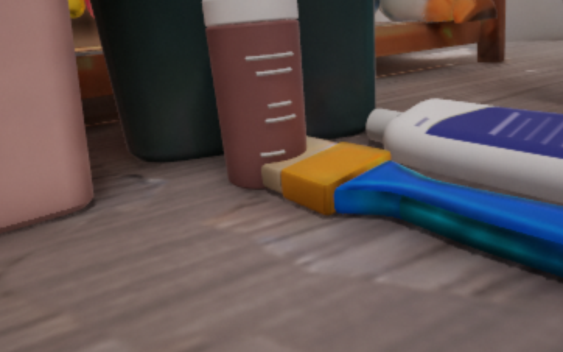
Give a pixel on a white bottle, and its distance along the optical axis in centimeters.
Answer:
(532,148), 14.7 centimeters

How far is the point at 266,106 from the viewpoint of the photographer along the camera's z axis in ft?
0.527

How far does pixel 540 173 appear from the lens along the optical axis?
0.468 ft

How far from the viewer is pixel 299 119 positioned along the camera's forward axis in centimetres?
17.1

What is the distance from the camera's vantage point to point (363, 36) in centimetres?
22.5

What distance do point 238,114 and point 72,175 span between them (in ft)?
0.234

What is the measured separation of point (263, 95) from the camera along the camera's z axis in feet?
0.521

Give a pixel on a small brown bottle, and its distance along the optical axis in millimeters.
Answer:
(248, 122), 163 millimeters

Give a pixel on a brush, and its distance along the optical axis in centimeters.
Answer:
[356,178], 14.8 centimeters

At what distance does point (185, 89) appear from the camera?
0.211 metres

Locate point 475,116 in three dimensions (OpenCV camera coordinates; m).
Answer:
(0.087, -0.027, 0.179)

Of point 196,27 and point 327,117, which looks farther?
point 327,117

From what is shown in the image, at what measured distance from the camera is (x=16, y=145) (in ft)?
0.489

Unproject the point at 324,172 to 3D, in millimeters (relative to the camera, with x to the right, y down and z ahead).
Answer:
(16, -2, 151)

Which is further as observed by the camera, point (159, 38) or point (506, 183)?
point (159, 38)

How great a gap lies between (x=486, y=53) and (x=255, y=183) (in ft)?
1.480

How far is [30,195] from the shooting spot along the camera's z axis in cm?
15.7

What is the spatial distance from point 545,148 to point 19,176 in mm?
194
